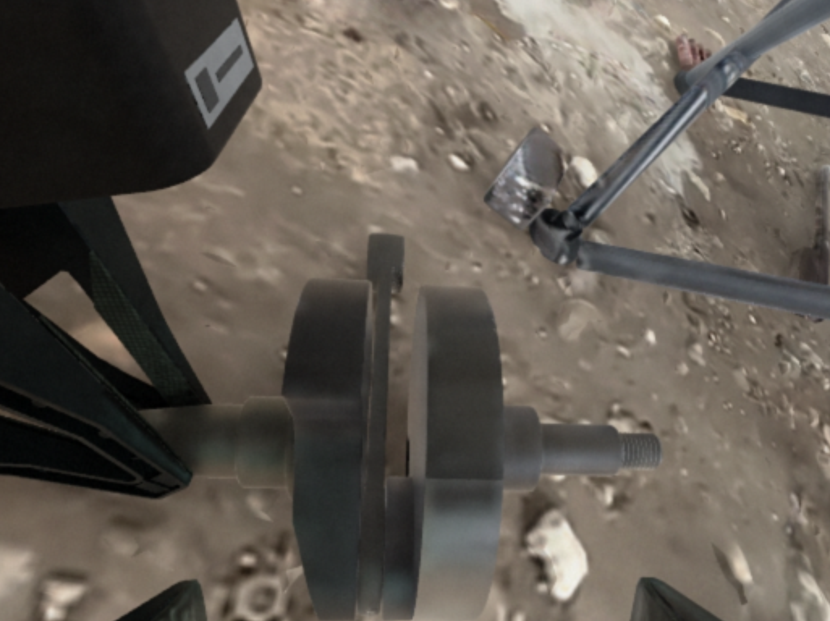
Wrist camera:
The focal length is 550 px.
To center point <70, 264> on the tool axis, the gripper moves 0.082 metres left and 0.049 metres up.
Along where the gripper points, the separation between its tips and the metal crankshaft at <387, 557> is 0.047 metres.
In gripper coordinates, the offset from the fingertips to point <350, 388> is 0.015 metres left, 0.025 metres up and 0.040 metres forward.
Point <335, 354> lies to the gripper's left.
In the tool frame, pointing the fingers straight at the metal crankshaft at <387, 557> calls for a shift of 0.009 metres left and 0.027 metres down.
